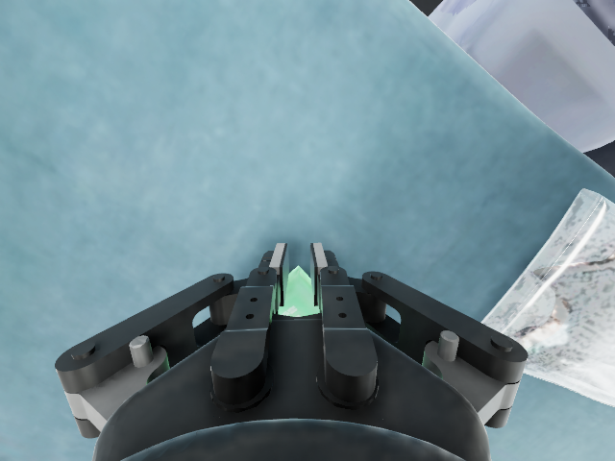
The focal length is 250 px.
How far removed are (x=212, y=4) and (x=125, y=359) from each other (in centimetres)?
16.9

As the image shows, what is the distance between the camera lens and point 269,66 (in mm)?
144

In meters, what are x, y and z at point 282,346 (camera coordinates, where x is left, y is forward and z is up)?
(0.007, 0.073, -0.033)

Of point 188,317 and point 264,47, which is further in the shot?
point 264,47

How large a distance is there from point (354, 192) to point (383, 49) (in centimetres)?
8.1

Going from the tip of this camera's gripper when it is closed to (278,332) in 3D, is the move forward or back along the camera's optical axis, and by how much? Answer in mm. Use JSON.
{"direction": "back", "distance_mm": 76}

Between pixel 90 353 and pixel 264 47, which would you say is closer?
pixel 90 353

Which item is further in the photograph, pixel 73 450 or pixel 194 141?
pixel 73 450

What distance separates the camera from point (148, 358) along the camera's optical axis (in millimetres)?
75

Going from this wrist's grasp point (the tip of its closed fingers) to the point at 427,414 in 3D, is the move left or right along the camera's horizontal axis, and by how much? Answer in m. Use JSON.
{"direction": "right", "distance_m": 0.031}

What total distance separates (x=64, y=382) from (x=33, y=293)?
179mm

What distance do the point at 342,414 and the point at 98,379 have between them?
0.214ft

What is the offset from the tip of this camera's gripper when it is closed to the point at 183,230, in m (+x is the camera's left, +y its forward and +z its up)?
(0.079, 0.016, 0.020)

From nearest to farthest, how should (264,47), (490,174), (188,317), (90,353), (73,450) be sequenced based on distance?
(90,353) < (188,317) < (264,47) < (490,174) < (73,450)

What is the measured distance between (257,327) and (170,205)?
0.128m

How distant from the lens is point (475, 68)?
0.146 meters

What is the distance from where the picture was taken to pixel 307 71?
0.145 metres

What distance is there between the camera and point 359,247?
178 millimetres

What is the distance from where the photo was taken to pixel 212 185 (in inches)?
6.40

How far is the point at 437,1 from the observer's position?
23.1 centimetres

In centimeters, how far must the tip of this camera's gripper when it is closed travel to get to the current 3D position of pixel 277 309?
4.1

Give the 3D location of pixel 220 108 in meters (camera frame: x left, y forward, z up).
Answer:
(0.051, 0.149, 0.072)

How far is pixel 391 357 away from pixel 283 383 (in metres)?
0.030

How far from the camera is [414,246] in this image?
17.8 cm

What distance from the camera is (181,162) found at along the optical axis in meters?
0.158

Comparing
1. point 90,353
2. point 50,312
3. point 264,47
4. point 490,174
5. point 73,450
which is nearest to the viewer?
point 90,353

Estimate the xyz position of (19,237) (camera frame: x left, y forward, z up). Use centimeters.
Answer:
(19.3, 17.0, -0.5)
